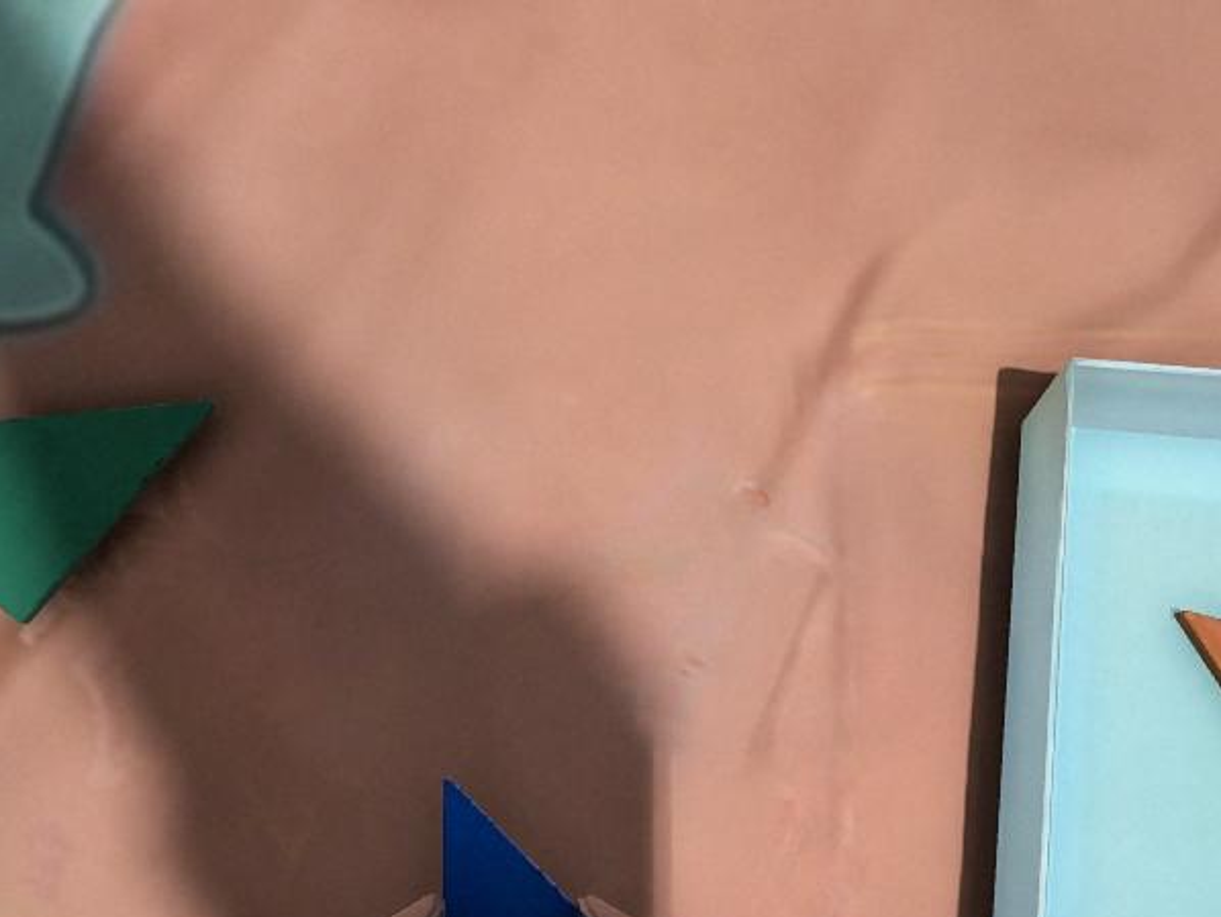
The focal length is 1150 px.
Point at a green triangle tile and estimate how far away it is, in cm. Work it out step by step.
Position in the image: (37, 527)
Opposite edges: (10, 418), (30, 622)
Size in the image = √((30 - 10)² + (622 - 418)²) = 205 px
Actual size ≈ 4.1 cm
Depth = focal length · actual size / size in the image = 1150 · 4.1 / 205 = 23.0 cm
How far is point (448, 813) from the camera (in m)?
0.179
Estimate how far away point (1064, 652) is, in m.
0.224
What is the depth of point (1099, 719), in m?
0.221
